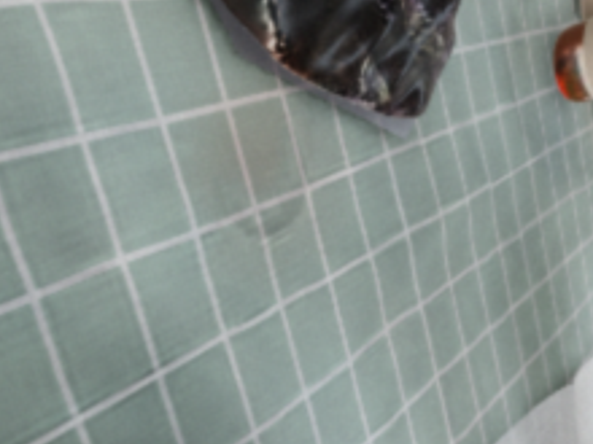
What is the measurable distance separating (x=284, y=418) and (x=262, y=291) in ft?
0.20

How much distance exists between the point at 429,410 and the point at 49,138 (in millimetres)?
278

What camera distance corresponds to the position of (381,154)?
1.237 feet

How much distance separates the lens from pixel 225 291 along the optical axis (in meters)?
0.27

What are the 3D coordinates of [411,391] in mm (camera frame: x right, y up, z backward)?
(66, -101, -375)

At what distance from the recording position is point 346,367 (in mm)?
331

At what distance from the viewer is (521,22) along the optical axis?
0.55 meters

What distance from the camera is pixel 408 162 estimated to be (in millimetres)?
396

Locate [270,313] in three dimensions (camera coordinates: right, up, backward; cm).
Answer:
(-1.2, -4.3, -29.3)

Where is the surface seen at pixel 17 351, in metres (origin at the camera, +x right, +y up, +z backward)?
(-0.093, -0.043, -0.198)

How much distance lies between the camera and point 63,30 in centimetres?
22.9

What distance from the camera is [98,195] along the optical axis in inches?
9.08

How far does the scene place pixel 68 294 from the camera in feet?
0.71

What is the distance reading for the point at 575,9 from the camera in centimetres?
64.2

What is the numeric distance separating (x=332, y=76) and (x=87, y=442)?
20.6cm

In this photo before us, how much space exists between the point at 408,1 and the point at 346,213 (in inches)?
4.45
